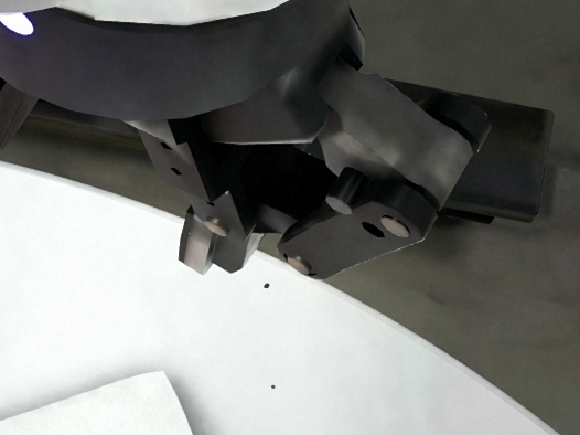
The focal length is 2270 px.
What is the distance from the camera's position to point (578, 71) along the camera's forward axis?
61.51 inches

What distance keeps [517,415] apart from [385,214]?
35.5cm

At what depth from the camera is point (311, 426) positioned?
2.387 feet

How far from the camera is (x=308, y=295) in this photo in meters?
0.739

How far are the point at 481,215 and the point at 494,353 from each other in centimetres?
9.3

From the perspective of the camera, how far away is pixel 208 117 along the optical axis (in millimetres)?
398

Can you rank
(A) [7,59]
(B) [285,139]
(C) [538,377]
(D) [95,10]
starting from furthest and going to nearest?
(C) [538,377], (B) [285,139], (A) [7,59], (D) [95,10]

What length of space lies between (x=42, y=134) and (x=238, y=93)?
1167 mm

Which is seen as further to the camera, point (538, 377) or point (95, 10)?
point (538, 377)

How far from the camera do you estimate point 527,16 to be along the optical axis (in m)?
1.569

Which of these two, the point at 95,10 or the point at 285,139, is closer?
the point at 95,10

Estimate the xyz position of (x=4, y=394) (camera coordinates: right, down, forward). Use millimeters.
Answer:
(-91, 56, 721)

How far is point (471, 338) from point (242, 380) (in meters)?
0.788

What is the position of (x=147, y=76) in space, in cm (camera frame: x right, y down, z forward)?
(-2.2, -2.1, 34.2)

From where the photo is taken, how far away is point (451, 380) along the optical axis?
736 millimetres

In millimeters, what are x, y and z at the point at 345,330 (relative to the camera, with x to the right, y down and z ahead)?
(18, 37, 737)

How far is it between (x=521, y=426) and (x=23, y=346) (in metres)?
0.162

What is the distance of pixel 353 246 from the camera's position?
1.357 ft

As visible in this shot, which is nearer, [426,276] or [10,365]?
[10,365]

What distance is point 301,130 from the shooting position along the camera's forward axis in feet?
1.254

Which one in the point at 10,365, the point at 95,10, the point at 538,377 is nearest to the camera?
the point at 95,10

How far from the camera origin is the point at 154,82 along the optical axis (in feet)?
1.128

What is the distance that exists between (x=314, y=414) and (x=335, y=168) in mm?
334
